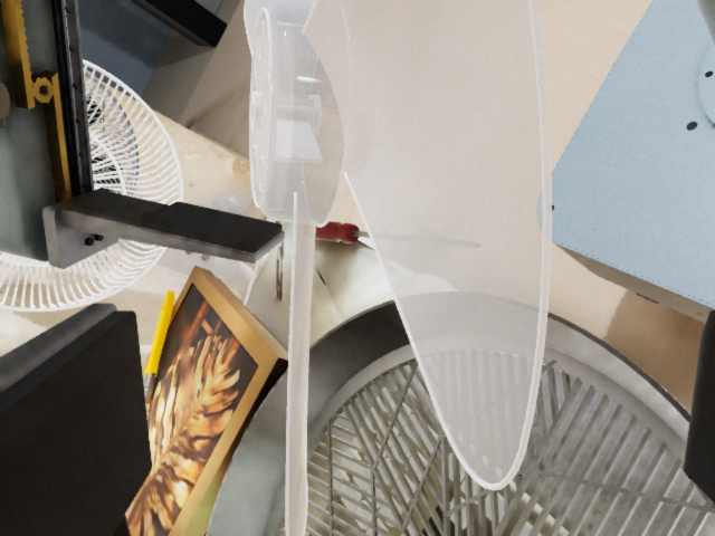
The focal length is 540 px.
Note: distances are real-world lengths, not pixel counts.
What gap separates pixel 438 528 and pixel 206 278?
0.347 meters

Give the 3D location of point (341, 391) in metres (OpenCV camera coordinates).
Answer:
(-0.013, 0.099, 0.429)

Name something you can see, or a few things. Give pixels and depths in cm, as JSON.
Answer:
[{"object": "clear fan blade", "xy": [448, 91], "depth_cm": 9.0}]

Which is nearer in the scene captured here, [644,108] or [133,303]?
[644,108]

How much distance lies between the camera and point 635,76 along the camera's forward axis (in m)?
0.763

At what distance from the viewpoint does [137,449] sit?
0.083 m

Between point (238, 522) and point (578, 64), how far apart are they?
127.5 cm

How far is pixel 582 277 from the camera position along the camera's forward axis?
3.595 feet

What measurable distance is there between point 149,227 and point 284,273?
40.8cm

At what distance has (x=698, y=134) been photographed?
67.0cm

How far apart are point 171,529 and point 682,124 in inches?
29.23

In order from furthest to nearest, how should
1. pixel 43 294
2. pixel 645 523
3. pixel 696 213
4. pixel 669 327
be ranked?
pixel 43 294 → pixel 669 327 → pixel 696 213 → pixel 645 523

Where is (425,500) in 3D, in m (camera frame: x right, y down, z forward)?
(0.044, 0.152, 0.349)

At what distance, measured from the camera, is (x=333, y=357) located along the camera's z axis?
41.0cm

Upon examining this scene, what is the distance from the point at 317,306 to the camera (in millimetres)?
557

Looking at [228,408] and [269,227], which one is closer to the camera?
[269,227]

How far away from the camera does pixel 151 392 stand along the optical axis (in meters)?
0.562

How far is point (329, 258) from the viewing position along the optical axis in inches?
22.50
